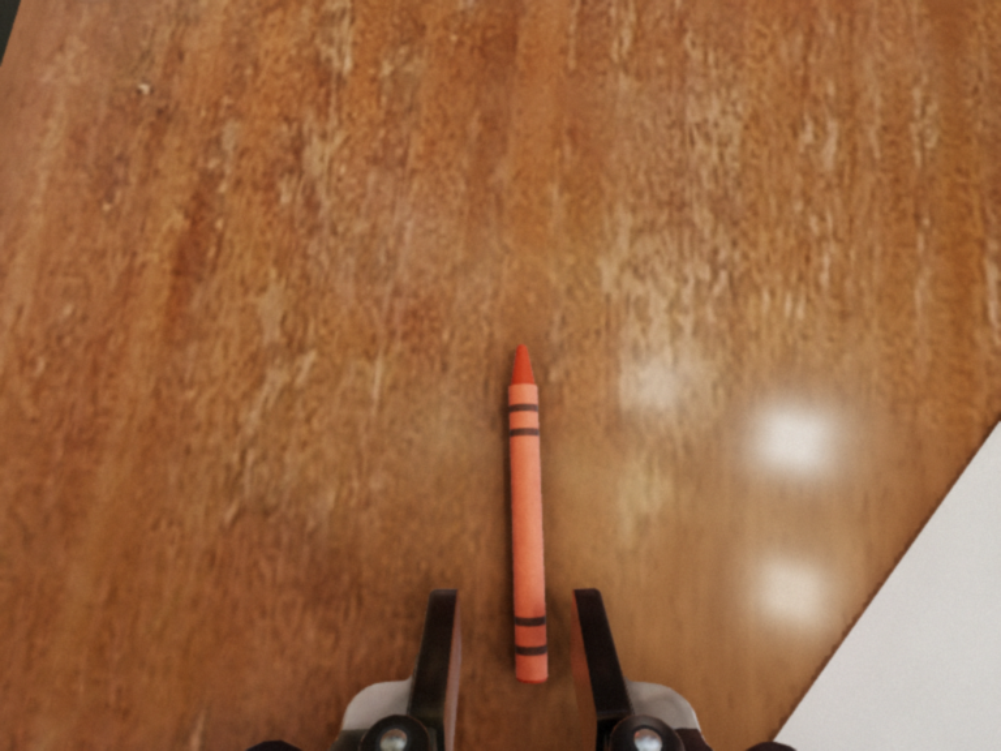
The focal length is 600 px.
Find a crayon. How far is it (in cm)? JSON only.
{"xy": [520, 434], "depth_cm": 15.9}
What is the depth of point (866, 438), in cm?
16.6
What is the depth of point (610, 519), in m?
0.162
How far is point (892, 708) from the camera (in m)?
0.149
